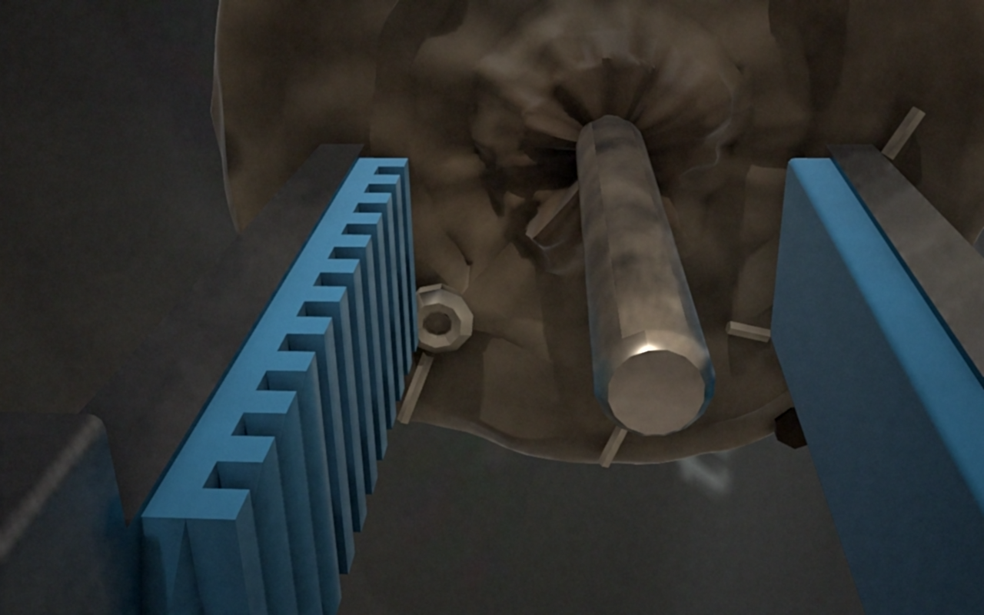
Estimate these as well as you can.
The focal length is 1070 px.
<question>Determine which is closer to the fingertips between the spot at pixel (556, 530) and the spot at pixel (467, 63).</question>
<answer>the spot at pixel (467, 63)</answer>
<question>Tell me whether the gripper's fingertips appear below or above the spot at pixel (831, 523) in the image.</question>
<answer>above</answer>
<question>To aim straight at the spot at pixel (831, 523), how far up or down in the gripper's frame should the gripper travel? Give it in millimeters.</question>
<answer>down by 81 mm</answer>
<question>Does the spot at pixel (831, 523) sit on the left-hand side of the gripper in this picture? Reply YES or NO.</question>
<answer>NO</answer>
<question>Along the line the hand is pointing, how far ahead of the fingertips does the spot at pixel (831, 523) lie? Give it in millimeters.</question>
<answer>73 mm</answer>
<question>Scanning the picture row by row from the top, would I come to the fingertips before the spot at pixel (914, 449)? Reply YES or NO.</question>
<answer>YES</answer>
